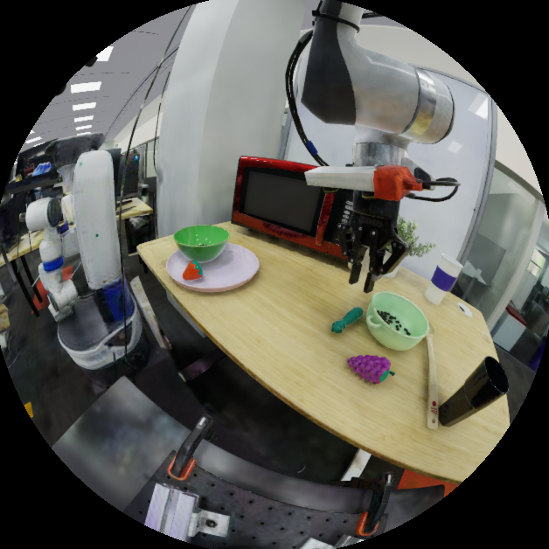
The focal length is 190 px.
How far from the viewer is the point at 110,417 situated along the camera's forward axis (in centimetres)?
15.8

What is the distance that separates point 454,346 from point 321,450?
835 mm

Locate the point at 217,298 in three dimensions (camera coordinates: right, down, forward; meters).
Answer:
(-0.122, 0.051, 0.399)

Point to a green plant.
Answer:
(409,232)

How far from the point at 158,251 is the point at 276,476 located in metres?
0.63

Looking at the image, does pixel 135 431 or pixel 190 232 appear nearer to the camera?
pixel 135 431

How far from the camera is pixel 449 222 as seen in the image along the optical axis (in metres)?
0.57

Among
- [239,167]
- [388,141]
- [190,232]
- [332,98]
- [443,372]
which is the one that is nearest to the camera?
[332,98]

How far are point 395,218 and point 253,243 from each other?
0.50 metres

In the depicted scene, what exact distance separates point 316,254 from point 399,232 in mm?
303

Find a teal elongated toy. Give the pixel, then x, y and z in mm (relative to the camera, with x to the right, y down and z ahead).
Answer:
(346, 322), at (145, 96, 364)

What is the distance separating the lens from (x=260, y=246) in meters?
0.66

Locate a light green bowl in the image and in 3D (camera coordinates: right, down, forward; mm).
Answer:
(406, 314), at (334, 100, 403)

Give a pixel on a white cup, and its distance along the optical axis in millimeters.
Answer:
[445,271], 446 millimeters

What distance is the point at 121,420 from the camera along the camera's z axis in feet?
0.54

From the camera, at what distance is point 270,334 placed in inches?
13.35

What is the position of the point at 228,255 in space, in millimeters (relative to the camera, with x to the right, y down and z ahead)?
(-136, -56, 562)

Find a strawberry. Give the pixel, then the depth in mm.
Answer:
(191, 274), 413 mm

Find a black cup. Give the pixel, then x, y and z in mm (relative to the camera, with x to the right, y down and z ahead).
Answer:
(450,401), at (297, 214, 177)

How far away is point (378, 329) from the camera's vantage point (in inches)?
13.21

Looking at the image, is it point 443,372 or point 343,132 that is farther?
point 343,132

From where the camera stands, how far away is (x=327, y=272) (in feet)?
1.87

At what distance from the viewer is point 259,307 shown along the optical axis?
0.40m
